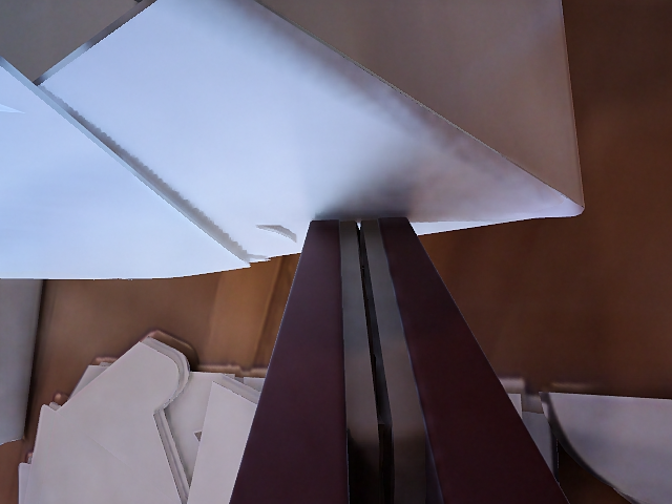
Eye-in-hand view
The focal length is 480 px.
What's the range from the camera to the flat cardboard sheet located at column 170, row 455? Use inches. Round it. 9 inches
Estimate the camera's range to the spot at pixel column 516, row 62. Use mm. 47 millimeters
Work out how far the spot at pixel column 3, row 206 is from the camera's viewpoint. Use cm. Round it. 4 centimeters
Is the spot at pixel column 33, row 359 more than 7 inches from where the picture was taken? yes
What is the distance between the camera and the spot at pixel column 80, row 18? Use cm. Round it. 14 centimeters
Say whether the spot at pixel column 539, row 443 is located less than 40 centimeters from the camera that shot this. yes
